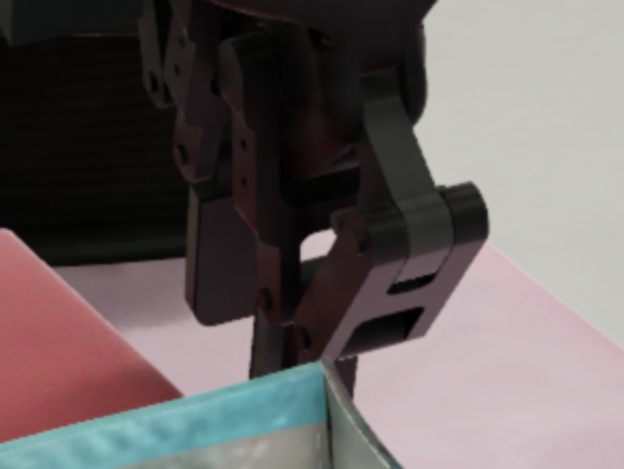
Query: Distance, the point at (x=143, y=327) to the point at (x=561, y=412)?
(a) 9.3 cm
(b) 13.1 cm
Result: b
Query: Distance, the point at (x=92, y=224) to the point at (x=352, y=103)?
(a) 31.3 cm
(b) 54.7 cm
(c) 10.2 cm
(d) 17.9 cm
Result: a
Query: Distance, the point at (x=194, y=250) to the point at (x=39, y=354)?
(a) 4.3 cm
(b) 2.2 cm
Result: a
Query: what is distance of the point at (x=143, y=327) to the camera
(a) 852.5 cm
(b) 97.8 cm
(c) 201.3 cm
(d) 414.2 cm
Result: b
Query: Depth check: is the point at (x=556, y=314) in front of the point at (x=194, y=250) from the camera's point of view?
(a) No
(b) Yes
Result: a
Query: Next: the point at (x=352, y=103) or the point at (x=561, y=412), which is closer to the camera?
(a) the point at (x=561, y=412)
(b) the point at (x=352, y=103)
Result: b
